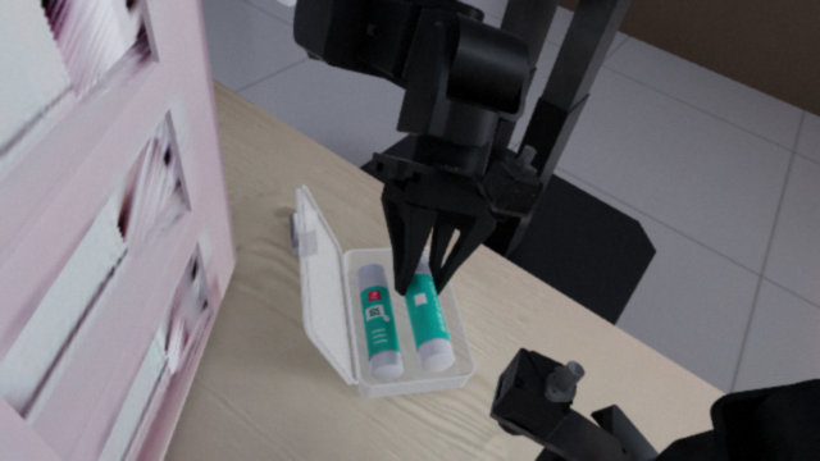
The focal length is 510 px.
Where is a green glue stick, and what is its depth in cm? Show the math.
Location: (422, 292)
Edge pixels: (403, 295), (435, 286)
Apparent size = √((435 − 403)² + (295 − 286)²) = 33 px
Real size ≈ 2.5 cm
Distance from the camera = focal length × real size / apparent size = 510 × 2.5 / 33 = 38.6 cm
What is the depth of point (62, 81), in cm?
19.5
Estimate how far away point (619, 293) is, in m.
0.99
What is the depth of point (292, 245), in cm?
46.1
